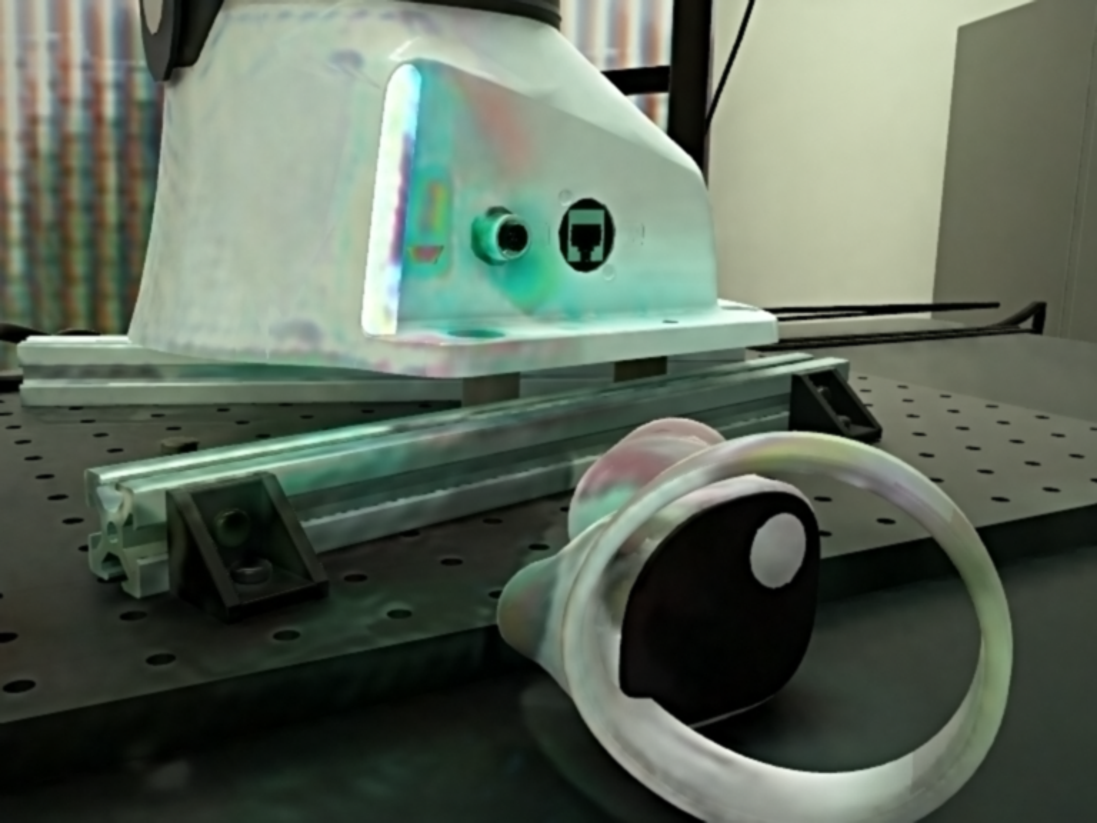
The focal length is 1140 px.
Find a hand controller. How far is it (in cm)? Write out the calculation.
Position in the image: (644, 630)
Endpoints: (658, 794), (896, 457)
Size in pixels = √((896 - 658)² + (794 - 457)²) = 413 px
Real size ≈ 6.8 cm
Distance from the camera = focal length × real size / size in pixels = 1140 × 6.8 / 413 = 18.8 cm
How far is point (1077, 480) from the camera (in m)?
0.382
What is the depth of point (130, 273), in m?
1.538
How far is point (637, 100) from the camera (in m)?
1.535
